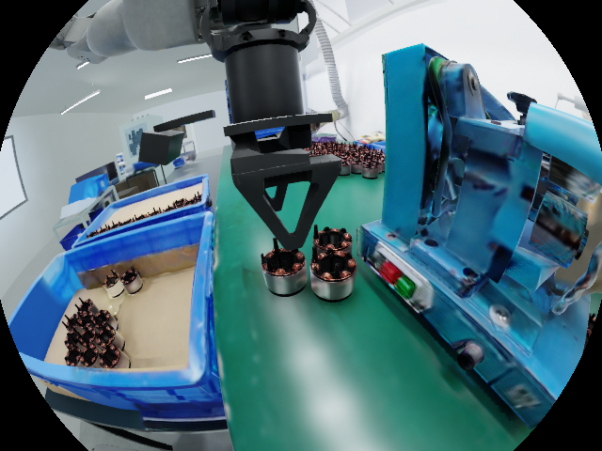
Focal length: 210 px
From where the picture was taken, the copper wound stator near <332, 276> is about 20 cm away.
Measured from the camera, the wound stators near <92, 324> is 23 cm away.
Relative to the blue bin near <202, 365>, the point at <330, 229> is further back by 13 cm.
In the real scene, the wound stators near <92, 324> and the blue bin near <202, 365> are separated by 32 cm, point to point.
In camera coordinates, the blue machine near <432, 244> has a depth of 16 cm.
Out of the point at <360, 249> and the point at <289, 11>, closest to the camera is the point at <289, 11>.
Measured from the camera, the point at <356, 344> sits behind the point at <443, 65> by 6 cm.
